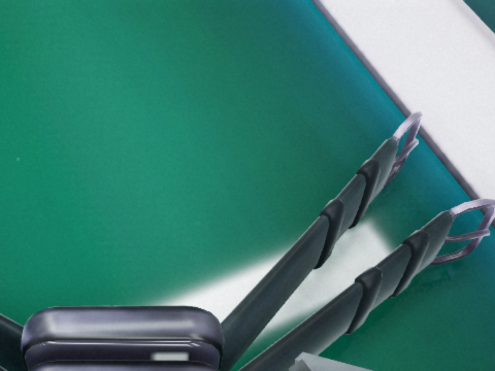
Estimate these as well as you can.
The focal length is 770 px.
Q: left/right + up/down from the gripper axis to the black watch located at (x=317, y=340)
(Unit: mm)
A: Right: 42 millimetres, down: 14 millimetres.
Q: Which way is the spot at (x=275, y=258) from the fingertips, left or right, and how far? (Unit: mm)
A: Right: 38 millimetres.
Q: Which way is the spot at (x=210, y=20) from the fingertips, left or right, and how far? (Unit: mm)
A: Right: 26 millimetres.
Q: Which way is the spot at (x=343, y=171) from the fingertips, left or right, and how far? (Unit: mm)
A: Right: 61 millimetres.
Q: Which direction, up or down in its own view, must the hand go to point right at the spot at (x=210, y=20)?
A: Up.
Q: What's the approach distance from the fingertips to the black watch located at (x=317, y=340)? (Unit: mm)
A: 46 millimetres.
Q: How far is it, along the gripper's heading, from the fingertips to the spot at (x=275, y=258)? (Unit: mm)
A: 82 millimetres.
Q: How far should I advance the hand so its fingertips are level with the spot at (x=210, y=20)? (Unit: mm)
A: 145 millimetres.
